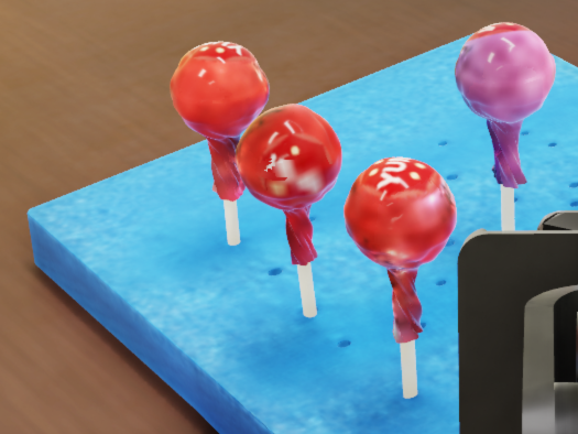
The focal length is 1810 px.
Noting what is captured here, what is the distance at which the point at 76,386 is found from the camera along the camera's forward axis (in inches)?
19.49

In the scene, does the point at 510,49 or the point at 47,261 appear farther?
the point at 47,261

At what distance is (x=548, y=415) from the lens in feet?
0.886

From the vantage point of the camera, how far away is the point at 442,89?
0.584 metres

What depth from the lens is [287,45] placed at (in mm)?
661

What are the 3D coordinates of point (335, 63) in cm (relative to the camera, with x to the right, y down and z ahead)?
(1.6, -5.5, 64.6)

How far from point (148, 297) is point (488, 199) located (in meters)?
0.104

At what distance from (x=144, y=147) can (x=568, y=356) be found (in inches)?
12.37

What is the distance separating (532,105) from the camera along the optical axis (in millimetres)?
472

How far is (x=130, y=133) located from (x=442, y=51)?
10.9 centimetres

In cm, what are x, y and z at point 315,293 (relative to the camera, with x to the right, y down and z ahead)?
(0.7, 2.1, 49.1)

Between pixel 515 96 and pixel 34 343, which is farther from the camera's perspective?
pixel 34 343

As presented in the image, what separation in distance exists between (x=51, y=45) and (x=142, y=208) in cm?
16.1

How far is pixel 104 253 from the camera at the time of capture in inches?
20.35

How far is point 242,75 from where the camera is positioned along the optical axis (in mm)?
479

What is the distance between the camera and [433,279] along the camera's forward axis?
19.39 inches

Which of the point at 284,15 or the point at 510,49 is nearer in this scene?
the point at 510,49
